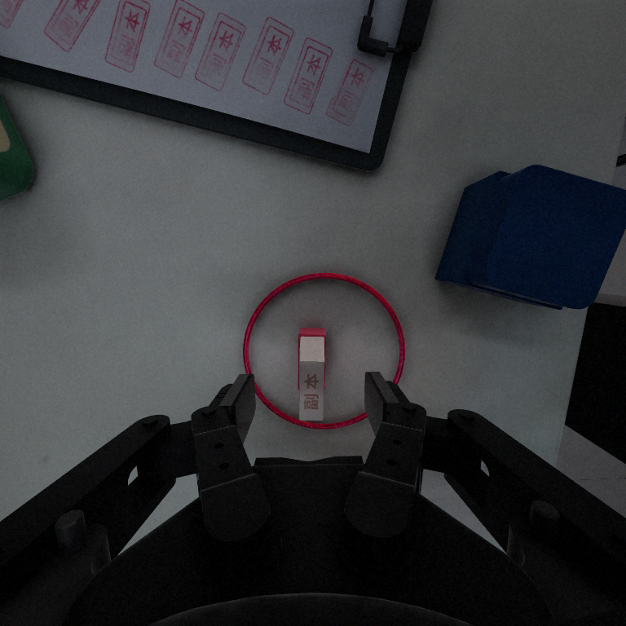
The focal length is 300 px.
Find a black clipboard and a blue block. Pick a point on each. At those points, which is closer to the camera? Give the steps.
Black clipboard: pixel (127, 101), depth ≈ 18.3 cm
Blue block: pixel (515, 250), depth ≈ 14.7 cm
Compare the depths: 14.7 < 18.3
Closer: blue block
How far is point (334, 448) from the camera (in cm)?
22.8
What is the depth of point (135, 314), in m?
0.210
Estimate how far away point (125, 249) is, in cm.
20.2
